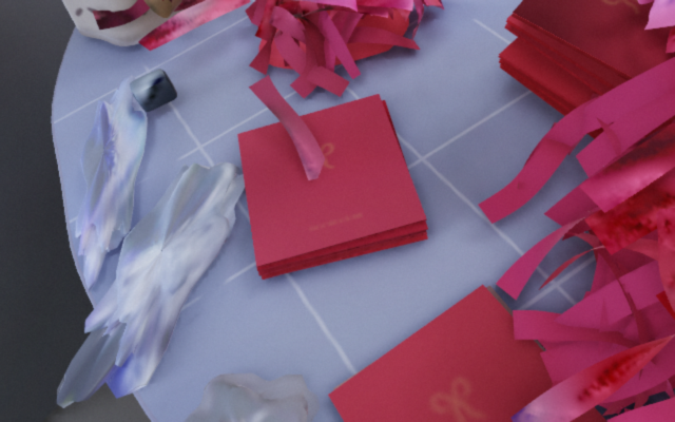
Query: i need the depth for the flat red packaging at (359, 164)
I need it in inches.
Result: 16.2
Query: Which is more close to camera, the spot at pixel (310, 146) or the spot at pixel (550, 5)?
Result: spot at pixel (550, 5)
Query: The spot at pixel (362, 418) is how far from the camera in inches?
Result: 12.8
Query: Need to know how much deeper the spot at pixel (21, 415) is than the spot at pixel (514, 268). I need it in inches.
Result: 31.6
Query: I want to know how far the spot at pixel (297, 310) is from the camera. I need it in inches.
Result: 15.0
Query: Say the depth of the spot at pixel (546, 156). I need it in inches.
Result: 14.2
